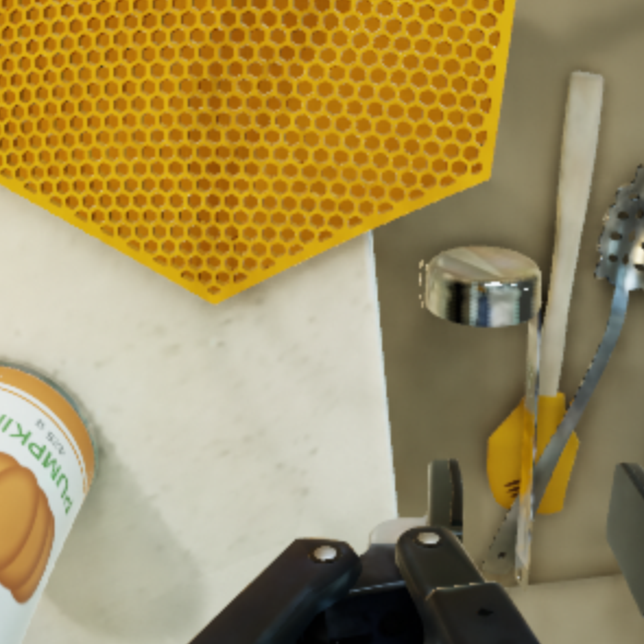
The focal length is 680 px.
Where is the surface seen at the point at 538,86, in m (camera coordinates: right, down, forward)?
(0.120, -0.141, 0.371)

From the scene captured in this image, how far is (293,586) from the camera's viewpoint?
0.341ft

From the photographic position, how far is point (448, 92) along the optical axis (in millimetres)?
199

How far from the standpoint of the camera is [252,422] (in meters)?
0.255

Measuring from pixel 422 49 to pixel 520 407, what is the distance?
0.996 ft

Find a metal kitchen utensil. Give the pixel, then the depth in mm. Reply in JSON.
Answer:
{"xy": [483, 284], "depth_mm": 357}

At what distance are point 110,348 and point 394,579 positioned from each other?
0.536 ft

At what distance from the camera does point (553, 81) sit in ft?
1.212

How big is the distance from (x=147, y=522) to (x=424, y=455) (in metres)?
0.252

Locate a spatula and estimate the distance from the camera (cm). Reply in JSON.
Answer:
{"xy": [562, 289], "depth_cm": 40.2}

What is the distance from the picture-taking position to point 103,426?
0.259m

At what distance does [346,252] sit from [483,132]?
0.194ft

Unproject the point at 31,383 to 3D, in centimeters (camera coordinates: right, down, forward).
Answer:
(-10.9, 1.9, 24.2)

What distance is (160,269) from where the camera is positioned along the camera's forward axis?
22.4 cm

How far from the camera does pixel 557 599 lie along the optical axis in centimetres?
51.0

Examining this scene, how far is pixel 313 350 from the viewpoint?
241mm
